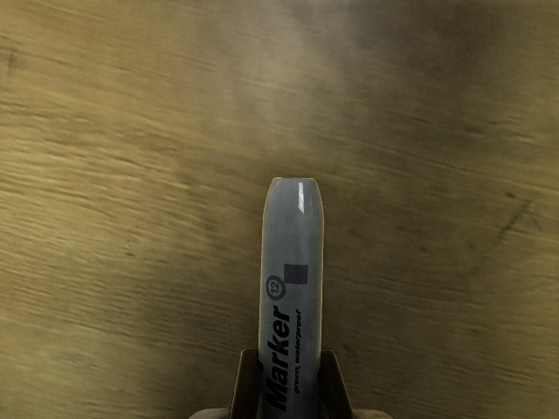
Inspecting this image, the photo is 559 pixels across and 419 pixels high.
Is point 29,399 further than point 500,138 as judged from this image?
Yes

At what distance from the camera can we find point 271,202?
10.5 cm

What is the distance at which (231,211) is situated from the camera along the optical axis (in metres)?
0.163

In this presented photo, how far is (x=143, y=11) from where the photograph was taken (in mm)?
150

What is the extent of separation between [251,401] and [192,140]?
0.363 ft

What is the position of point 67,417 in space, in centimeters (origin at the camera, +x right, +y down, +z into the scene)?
(-11.3, 11.1, 18.4)

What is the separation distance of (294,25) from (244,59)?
0.026 m

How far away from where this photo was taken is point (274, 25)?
5.89 inches

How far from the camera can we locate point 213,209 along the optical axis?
16.4 centimetres

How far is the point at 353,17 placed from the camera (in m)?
0.148

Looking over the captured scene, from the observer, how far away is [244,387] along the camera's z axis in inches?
3.95

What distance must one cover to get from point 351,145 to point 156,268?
11.0cm

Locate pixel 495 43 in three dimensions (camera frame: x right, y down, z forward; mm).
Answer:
(93, -72, 149)

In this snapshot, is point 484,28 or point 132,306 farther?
point 132,306

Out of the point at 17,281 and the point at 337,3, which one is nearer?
the point at 337,3

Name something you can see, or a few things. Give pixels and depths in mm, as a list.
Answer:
- marker (296, 285): 103 mm

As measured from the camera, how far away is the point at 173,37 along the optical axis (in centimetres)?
15.1

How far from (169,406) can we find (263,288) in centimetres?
12.0
